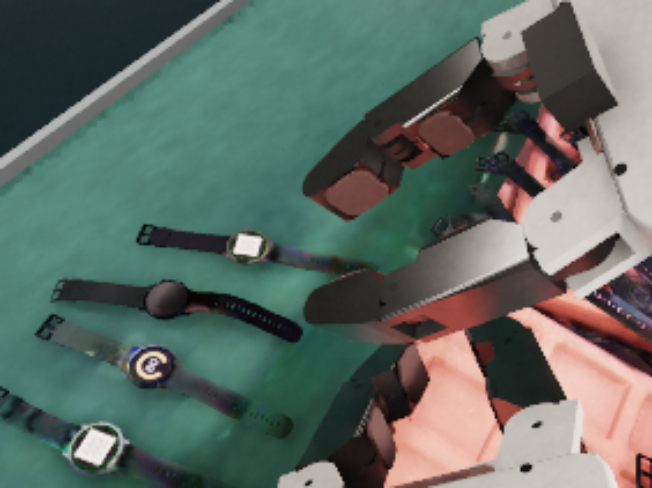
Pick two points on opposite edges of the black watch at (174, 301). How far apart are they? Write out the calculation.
Physical span ≈ 23.4 cm
Edge pixels: (58, 282), (295, 321)
Apparent span = √((295 − 58)² + (321 − 282)²) = 240 px
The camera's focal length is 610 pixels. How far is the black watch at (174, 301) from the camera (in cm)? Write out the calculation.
Distance from the camera = focal length × physical span ÷ apparent span = 610 × 23.4 ÷ 240 = 59.5 cm
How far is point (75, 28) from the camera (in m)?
0.777
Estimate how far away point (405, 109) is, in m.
0.322
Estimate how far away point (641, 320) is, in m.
0.564
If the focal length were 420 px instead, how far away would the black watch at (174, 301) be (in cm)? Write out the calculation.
Distance from the camera = focal length × physical span ÷ apparent span = 420 × 23.4 ÷ 240 = 41.0 cm
